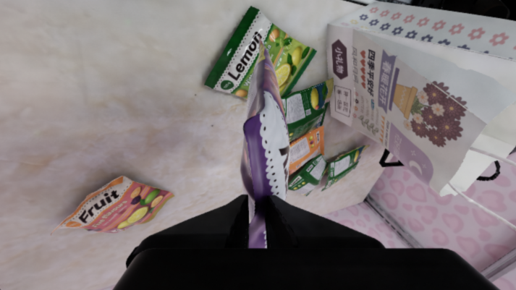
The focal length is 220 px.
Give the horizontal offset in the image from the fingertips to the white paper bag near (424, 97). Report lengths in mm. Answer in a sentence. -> Laterally, the white paper bag near (424, 97) lies away from the gripper tips by 208 mm right.
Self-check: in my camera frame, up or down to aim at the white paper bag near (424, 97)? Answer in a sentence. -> To be aimed dead at the white paper bag near (424, 97), I should move in my camera view up.
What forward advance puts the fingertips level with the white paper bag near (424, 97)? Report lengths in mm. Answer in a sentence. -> Along where the gripper points, the separation between its tips and the white paper bag near (424, 97) is 160 mm.
